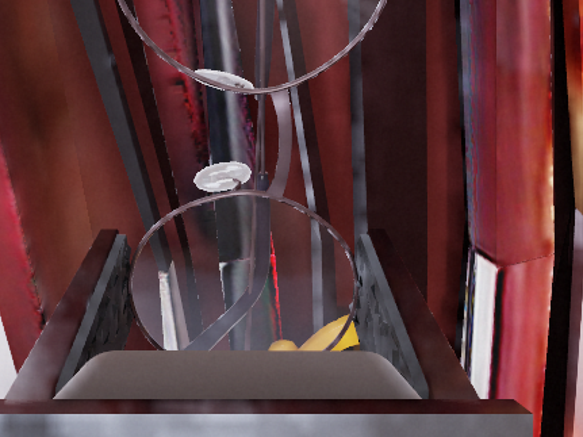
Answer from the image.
### Distance from camera to the surface at [437, 134]: does it exceed 10 cm? Answer yes or no.
yes

### How much is the distance from the surface at [494, 8] to the surface at [506, 176]? [cm] Digits only.
4.8

### What distance separates the surface at [411, 329] from the camera? [cm] Digits only.
10.7

### Tell me how far into the scene the surface at [506, 176] sits, measured from the camera. [cm] Digits only.
18.4

### The surface at [505, 255] is how far from the camera? [cm] Digits only.
19.4

### I want to know how far the surface at [505, 99] is from the camera. [cm] Digits only.
17.5

